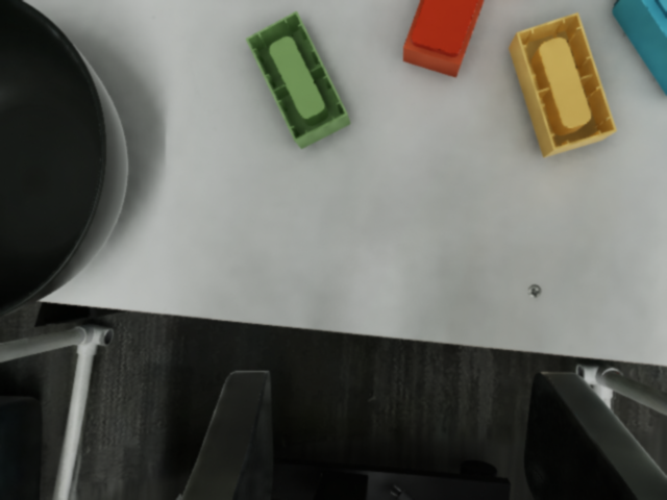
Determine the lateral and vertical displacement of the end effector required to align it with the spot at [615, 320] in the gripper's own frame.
Aligning the claw with the spot at [615, 320] in the end effector's frame takes 139 mm to the right and 64 mm down.
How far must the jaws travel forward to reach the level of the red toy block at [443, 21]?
The gripper's remaining advance to be level with the red toy block at [443, 21] is 216 mm.
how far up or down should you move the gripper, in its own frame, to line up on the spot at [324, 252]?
The up/down offset of the spot at [324, 252] from the tool axis, in the end effector's frame, is 36 mm down.
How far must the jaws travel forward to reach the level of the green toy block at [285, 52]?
The gripper's remaining advance to be level with the green toy block at [285, 52] is 223 mm.
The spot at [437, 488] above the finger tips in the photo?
No.
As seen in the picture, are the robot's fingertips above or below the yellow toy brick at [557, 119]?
In the picture, the robot's fingertips are below the yellow toy brick at [557, 119].
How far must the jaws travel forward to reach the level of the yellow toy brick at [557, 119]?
The gripper's remaining advance to be level with the yellow toy brick at [557, 119] is 199 mm.
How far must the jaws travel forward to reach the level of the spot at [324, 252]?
The gripper's remaining advance to be level with the spot at [324, 252] is 207 mm.
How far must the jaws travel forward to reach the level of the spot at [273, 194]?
The gripper's remaining advance to be level with the spot at [273, 194] is 222 mm.
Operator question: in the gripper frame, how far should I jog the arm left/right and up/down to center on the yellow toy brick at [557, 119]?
The in-plane displacement from the gripper axis to the yellow toy brick at [557, 119] amounts to 104 mm to the right and 39 mm up.
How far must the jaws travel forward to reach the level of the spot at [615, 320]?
The gripper's remaining advance to be level with the spot at [615, 320] is 177 mm.
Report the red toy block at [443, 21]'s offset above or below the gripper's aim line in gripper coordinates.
In the tool frame, the vertical correction needed to align with the red toy block at [443, 21] is 88 mm up.
